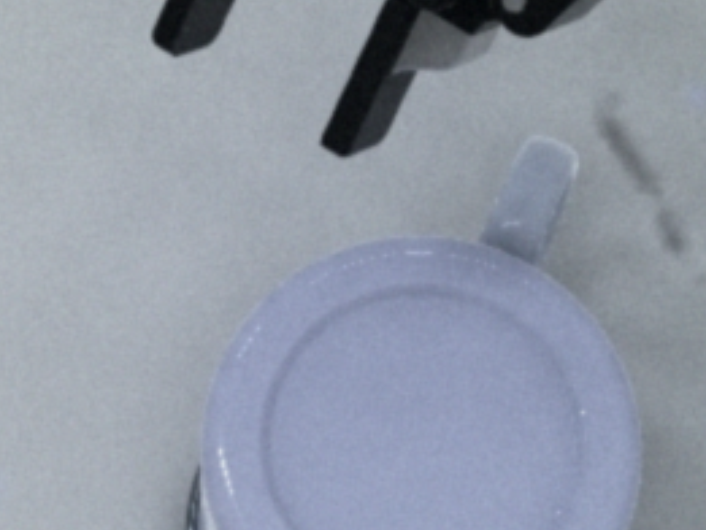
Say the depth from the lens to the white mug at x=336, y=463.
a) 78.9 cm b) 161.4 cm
a)
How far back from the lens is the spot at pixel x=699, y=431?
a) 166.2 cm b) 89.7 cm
b)
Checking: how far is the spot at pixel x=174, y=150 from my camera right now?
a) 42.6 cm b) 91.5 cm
b)
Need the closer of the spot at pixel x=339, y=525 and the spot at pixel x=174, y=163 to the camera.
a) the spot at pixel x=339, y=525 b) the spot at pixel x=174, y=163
a)
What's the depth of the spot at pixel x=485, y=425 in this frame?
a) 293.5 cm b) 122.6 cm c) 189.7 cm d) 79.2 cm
d)
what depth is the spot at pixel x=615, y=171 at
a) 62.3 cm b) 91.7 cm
b)
